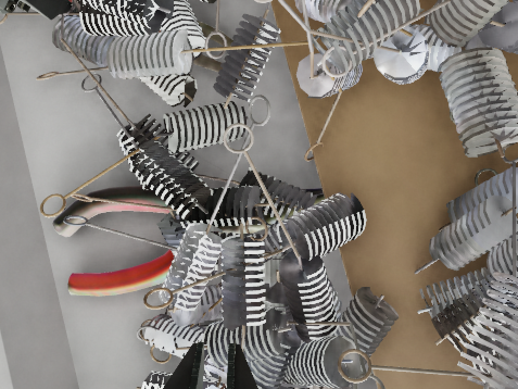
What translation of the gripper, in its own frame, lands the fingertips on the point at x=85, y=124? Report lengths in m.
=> To get to the point at x=85, y=124: 0.083 meters to the left, 0.024 meters up and 0.179 meters forward.
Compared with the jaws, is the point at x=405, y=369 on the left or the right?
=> From what I can see, right.
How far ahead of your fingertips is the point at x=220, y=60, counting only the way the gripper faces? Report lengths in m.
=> Close to 0.190 meters.
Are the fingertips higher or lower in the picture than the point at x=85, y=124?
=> In the picture, the fingertips appear lower than the point at x=85, y=124.
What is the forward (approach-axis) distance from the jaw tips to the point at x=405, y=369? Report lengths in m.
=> Around 0.030 meters to go.
